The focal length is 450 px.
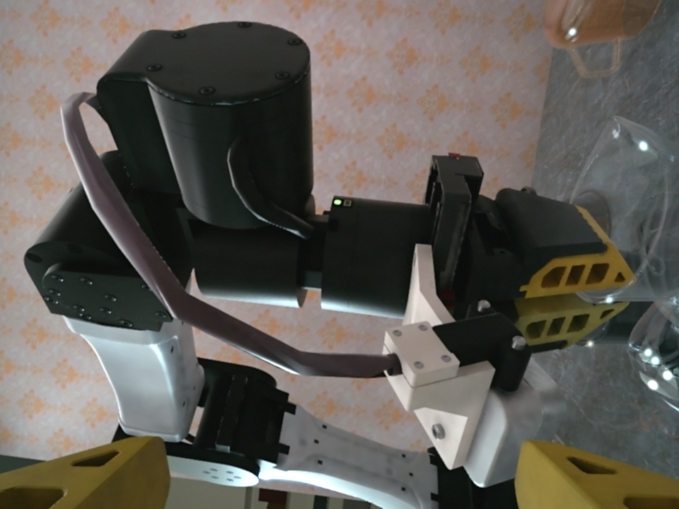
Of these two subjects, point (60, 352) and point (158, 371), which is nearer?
point (158, 371)

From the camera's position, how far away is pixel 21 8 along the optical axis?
0.79 m

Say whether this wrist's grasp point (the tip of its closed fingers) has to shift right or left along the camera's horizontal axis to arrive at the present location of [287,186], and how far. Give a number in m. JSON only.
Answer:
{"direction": "left", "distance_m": 0.020}

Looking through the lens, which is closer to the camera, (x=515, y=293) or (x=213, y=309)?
(x=213, y=309)

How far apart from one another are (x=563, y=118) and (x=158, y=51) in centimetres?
60.3

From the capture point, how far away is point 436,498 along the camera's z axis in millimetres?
476

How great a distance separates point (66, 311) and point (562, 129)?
621 millimetres

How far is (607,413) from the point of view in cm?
44.6

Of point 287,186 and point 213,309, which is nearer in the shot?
point 213,309

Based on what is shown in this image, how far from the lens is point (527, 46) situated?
767 millimetres

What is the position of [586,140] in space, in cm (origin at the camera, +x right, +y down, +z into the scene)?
(29.7, -13.7, 54.9)

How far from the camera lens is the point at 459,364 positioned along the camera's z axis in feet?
0.45

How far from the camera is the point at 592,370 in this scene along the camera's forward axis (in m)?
0.48

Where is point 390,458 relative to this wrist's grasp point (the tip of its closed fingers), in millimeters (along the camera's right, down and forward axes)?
(53, 168, 377)

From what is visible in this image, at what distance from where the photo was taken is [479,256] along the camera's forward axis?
0.601ft

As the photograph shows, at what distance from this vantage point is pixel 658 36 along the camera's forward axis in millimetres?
433

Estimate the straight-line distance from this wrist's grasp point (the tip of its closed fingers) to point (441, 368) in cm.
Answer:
4.8

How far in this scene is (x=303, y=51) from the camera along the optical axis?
0.518ft

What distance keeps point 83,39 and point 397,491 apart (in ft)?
2.83

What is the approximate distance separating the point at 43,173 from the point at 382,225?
0.84 metres

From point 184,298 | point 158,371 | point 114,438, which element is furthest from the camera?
point 114,438

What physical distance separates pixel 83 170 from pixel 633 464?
47.8 centimetres

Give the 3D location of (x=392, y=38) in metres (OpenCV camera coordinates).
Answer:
(0.091, -0.367, 0.773)

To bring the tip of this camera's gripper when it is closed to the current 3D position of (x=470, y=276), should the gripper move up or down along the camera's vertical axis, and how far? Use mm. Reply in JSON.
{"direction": "up", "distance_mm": 32}

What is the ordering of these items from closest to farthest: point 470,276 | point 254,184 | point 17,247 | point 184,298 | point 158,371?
point 184,298, point 254,184, point 470,276, point 158,371, point 17,247

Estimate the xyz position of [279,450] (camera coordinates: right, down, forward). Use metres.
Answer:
(-0.053, 0.174, 0.402)

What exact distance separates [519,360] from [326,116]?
715mm
